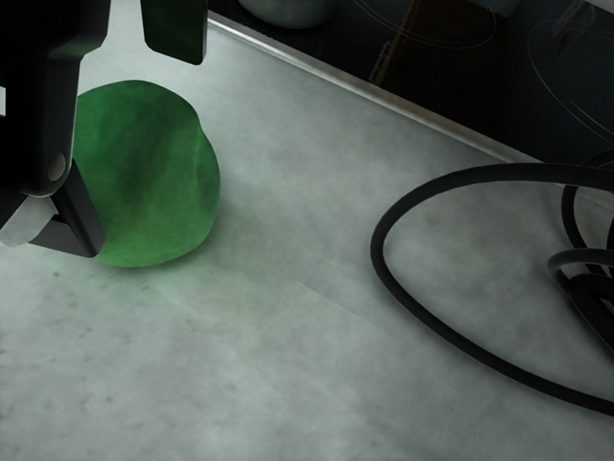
What depth does the camera see the spot at x=612, y=440 at, in centimetres?
Answer: approx. 17.0 centimeters
Can you tell if the spot at x=169, y=122 is closer to the camera than the spot at x=451, y=238?
Answer: yes
Now determine: the spot at x=505, y=14 or the black cable at pixel x=589, y=174, which is farther from the camera?
Answer: the spot at x=505, y=14
